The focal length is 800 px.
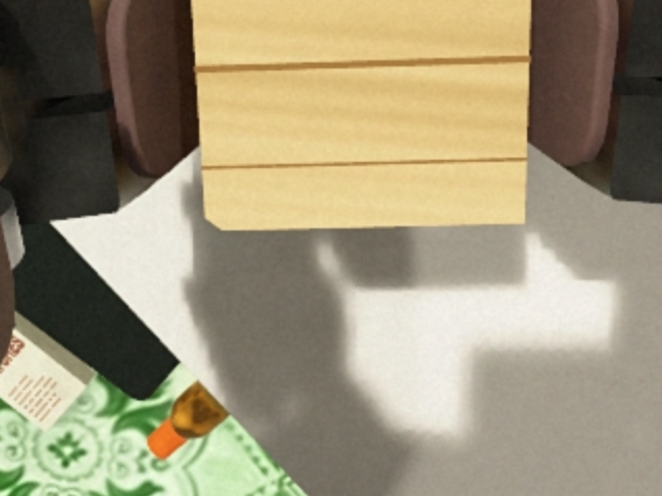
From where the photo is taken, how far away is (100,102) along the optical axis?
109 mm

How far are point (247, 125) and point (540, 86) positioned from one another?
0.04 meters

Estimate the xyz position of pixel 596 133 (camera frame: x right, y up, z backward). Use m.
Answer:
(0.036, 0.016, -0.109)

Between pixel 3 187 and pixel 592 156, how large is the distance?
82mm

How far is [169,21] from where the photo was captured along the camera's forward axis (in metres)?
0.12

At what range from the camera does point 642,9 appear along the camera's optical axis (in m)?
0.10

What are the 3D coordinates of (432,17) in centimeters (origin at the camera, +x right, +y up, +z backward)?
(1.4, 3.2, -10.9)

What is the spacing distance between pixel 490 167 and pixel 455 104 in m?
0.01

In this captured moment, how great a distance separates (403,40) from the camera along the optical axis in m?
0.11

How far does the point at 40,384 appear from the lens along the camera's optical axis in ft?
1.98

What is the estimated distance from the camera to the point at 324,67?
0.11m

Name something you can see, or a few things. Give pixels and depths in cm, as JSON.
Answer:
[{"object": "pale rectangular wood block", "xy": [297, 94], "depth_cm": 11.2}]

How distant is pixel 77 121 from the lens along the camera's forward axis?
10.5cm

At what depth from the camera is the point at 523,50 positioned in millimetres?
111

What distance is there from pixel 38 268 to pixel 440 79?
0.53 m
